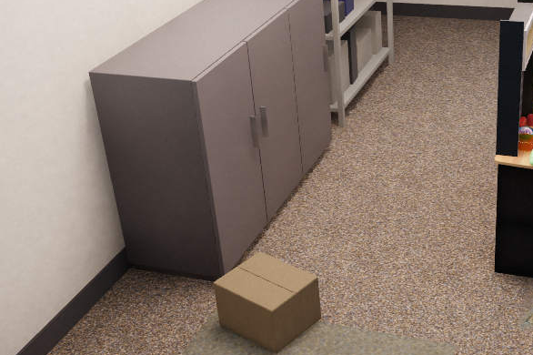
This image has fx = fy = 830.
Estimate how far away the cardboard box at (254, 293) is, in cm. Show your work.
True span ~ 38.3 cm
Edges: (222, 276), (313, 324)
Apparent span = sqrt((313 - 222)**2 + (324 - 276)**2) = 103 px
Distance from the camera = focal length * true span / apparent span = 830 * 38.3 / 103 = 308.6 cm
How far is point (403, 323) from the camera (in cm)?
312.2
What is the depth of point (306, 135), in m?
4.064
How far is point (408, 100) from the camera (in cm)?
496.0
